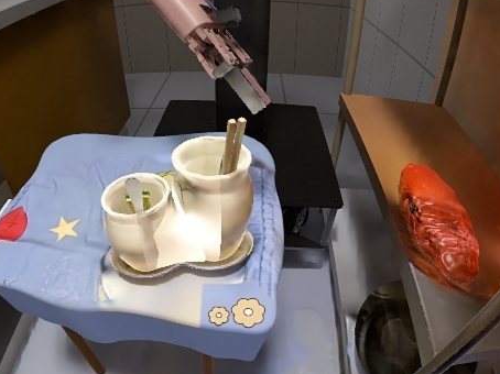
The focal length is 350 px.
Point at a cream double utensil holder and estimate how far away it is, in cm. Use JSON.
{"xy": [210, 205], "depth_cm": 37.0}
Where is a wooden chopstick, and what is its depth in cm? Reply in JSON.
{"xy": [241, 129], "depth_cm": 30.8}
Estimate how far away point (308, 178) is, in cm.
93.6
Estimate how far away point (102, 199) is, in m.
0.388
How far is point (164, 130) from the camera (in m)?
1.152
